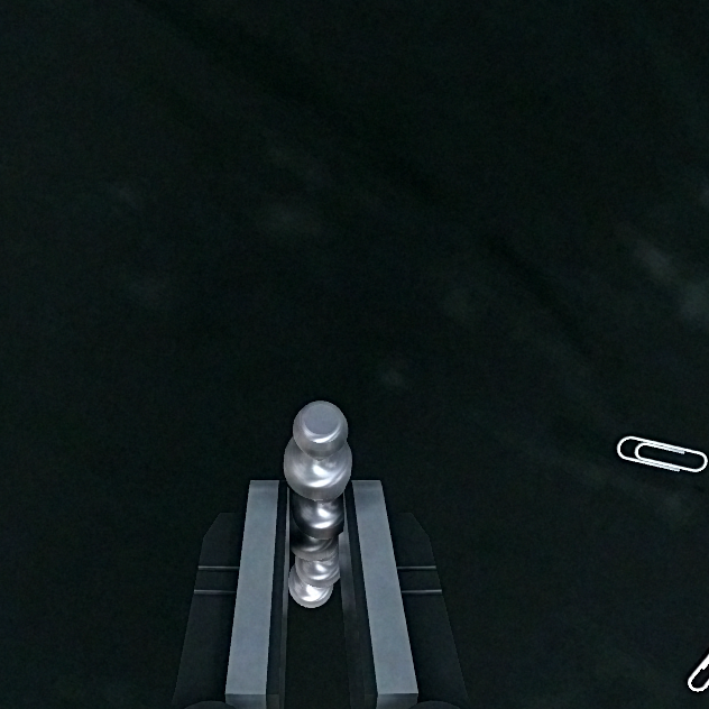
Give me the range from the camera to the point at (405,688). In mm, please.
79
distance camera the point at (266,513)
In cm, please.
9.9
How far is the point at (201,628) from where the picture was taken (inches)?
3.4
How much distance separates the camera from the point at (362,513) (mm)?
101
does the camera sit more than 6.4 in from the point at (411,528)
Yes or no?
No
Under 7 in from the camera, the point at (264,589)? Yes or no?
Yes
